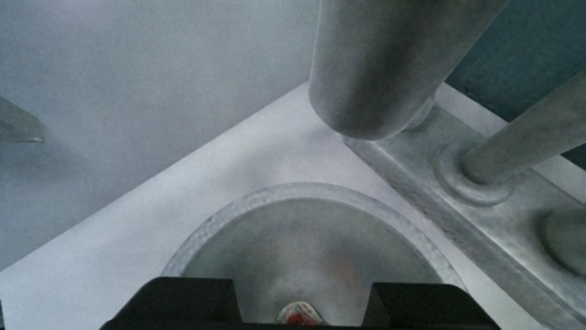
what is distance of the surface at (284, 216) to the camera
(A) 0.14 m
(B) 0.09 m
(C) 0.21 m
A
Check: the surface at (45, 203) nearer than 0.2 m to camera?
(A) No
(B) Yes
B
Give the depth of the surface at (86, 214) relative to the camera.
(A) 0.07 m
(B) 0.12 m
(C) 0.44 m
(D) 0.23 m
B
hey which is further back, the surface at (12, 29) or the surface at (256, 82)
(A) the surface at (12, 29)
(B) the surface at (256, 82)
B
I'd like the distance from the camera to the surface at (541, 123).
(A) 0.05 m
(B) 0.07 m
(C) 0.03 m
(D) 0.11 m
B
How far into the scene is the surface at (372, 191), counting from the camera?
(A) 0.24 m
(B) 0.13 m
B
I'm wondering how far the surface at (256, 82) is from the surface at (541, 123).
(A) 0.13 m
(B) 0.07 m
A
